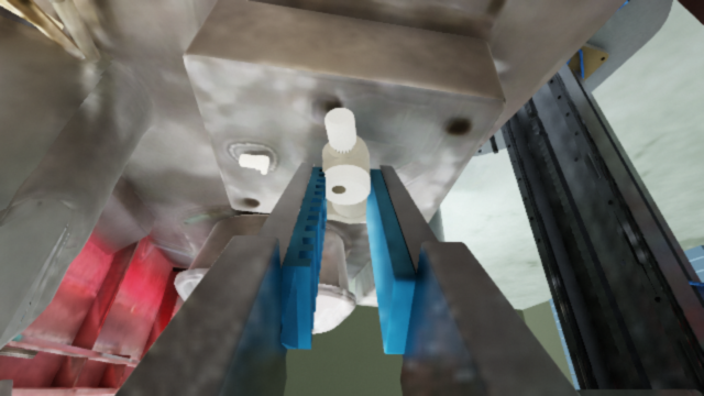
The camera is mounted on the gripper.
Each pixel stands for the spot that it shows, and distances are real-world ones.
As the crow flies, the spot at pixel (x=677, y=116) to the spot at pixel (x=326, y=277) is 167 cm.
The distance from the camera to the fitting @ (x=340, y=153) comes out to 8 cm.
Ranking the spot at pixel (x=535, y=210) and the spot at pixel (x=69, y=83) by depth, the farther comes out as the spot at pixel (x=535, y=210).
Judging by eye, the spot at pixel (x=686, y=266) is 39 cm from the camera.
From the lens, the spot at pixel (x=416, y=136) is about 11 cm away.
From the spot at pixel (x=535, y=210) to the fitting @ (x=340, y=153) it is 53 cm.
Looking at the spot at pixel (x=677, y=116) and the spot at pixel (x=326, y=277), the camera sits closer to the spot at pixel (x=326, y=277).
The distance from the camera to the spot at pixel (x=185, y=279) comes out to 21 cm.
